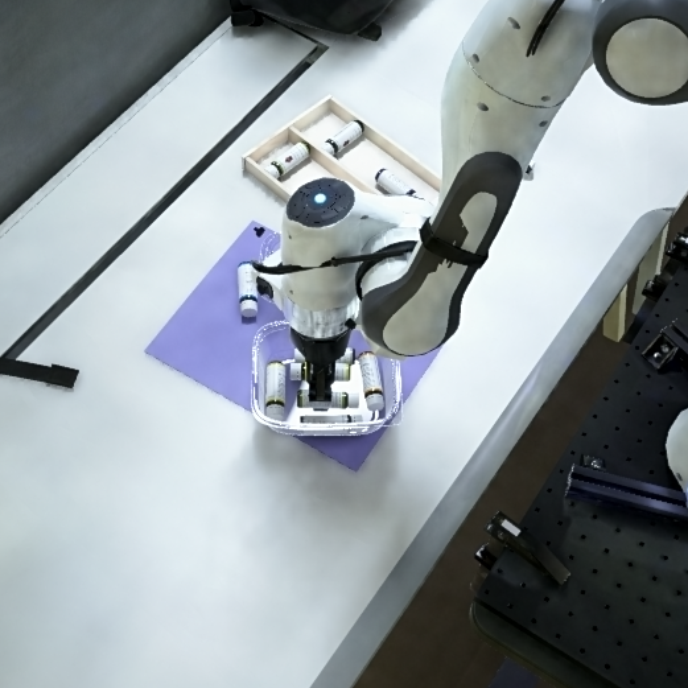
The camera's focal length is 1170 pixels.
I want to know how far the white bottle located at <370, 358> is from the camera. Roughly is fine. Approximately 1.5 m
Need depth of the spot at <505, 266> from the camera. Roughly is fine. Approximately 1.6 m
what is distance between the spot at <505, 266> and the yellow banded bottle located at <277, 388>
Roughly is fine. Approximately 0.4 m
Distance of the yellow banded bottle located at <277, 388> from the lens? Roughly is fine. Approximately 1.5 m
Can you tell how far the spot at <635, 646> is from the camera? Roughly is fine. Approximately 1.3 m
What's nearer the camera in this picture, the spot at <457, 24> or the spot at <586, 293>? The spot at <586, 293>
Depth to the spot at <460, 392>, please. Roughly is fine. Approximately 1.5 m
